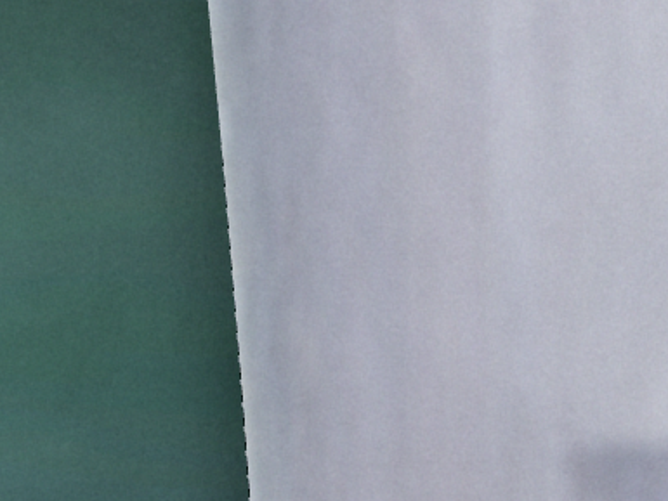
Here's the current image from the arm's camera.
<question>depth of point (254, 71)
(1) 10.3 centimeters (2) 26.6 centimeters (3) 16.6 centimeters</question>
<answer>1</answer>
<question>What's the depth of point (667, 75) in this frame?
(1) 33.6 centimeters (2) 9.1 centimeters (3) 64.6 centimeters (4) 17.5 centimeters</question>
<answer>2</answer>
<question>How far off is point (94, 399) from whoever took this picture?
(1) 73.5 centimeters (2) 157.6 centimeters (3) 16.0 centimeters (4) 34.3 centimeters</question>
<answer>3</answer>
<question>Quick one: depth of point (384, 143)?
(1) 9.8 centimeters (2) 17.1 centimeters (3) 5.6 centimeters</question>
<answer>1</answer>
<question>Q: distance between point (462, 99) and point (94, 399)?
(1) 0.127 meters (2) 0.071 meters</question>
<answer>2</answer>
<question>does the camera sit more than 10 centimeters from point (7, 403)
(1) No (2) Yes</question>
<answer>2</answer>
